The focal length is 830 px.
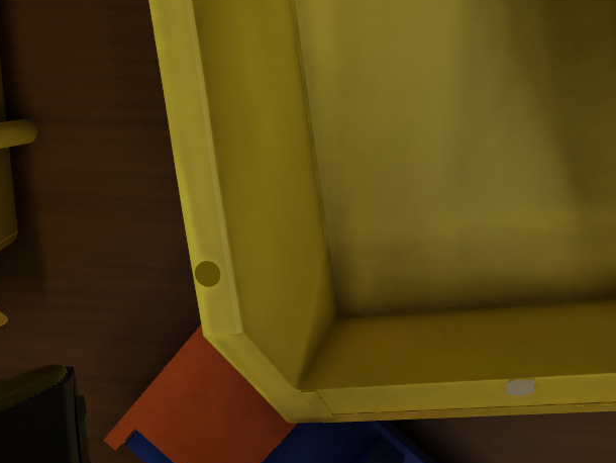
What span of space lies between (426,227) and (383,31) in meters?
0.057

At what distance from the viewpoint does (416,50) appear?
0.754ft

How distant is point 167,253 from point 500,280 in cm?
10.3

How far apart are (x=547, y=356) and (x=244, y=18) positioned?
0.358ft

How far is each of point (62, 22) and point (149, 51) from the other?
2.9 centimetres

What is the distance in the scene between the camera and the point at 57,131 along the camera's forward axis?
0.868 ft

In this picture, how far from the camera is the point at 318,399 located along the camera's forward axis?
0.211m

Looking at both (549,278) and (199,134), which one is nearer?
(199,134)

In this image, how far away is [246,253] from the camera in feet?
0.595

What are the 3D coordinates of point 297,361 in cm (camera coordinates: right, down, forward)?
(-0.3, 3.3, 21.1)

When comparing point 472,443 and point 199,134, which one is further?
point 472,443

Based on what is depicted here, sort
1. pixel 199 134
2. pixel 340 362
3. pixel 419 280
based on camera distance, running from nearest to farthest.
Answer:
pixel 199 134 → pixel 340 362 → pixel 419 280

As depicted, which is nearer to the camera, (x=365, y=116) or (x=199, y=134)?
(x=199, y=134)

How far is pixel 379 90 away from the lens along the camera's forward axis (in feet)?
0.769

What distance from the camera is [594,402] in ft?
0.677

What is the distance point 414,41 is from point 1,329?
165 mm

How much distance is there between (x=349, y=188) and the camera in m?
0.242

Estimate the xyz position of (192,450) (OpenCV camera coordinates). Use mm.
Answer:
(-33, 63, 244)

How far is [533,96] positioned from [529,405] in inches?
3.26

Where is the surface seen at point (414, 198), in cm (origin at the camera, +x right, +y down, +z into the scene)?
(3.1, -0.9, 23.8)

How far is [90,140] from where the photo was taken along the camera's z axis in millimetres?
262

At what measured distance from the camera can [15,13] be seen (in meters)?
0.260

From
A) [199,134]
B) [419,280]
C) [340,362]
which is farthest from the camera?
[419,280]
